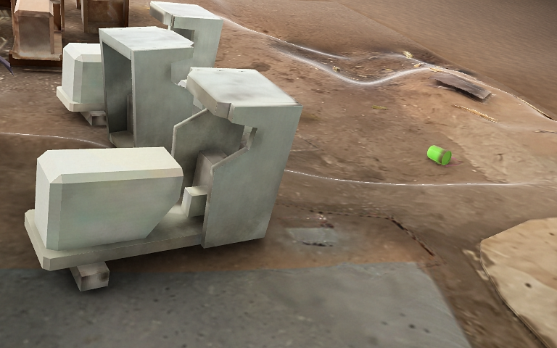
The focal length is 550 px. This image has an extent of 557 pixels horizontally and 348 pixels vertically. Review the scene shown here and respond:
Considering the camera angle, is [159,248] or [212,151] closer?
[159,248]

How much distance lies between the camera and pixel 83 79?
835 millimetres

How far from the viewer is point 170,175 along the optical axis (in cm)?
52.1

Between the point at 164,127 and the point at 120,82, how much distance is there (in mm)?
98

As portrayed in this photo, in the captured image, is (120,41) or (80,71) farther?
(80,71)

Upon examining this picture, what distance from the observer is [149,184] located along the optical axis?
1.678 feet

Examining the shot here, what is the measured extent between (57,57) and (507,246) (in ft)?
2.695

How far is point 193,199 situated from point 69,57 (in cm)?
40.0

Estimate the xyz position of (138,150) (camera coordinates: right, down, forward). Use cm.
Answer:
(-13.8, -2.3, 53.8)

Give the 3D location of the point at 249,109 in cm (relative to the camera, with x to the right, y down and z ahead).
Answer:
(-2.8, -6.0, 51.3)

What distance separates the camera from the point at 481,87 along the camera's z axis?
1278 millimetres

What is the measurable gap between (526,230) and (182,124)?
1.562ft

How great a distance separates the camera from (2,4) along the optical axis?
1.216 meters

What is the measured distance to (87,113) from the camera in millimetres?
868

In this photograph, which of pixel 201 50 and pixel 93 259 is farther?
pixel 201 50

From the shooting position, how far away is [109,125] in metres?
0.785

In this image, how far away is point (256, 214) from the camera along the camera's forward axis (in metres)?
0.592
